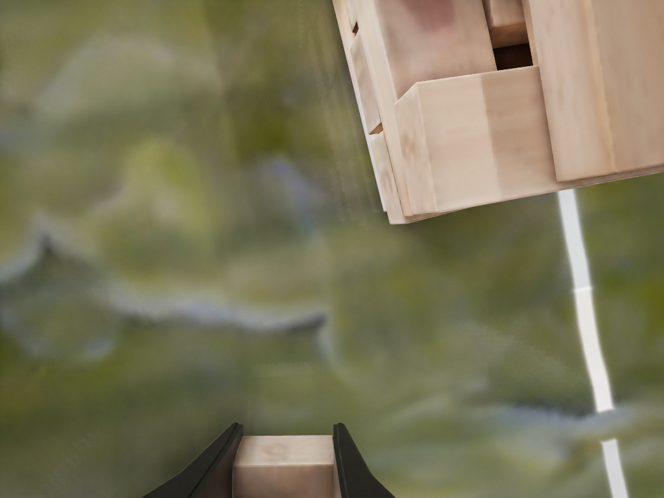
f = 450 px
is the spot at pixel (390,39) more distant from the lens than the spot at pixel (657,4)
Answer:
Yes.
How far does the wooden block at (504,122) lie from the point of view of this shot (inches)? Digits only.
Answer:
3.3
By how much does the camera's distance to the spot at pixel (114,216) exceed its distance to the spot at pixel (405,42) (inches)? Digits only.
Answer:
1.4
How far is the spot at pixel (609,106) from me, looking through this camera (inches)? Digits only.
Answer:
2.8
Give me the range from the camera to the spot at pixel (193,379). [inches] Digits only.
Answer:
5.4
Give me the range from the camera to the spot at pixel (93,448). [inches] Digits only.
Answer:
5.3
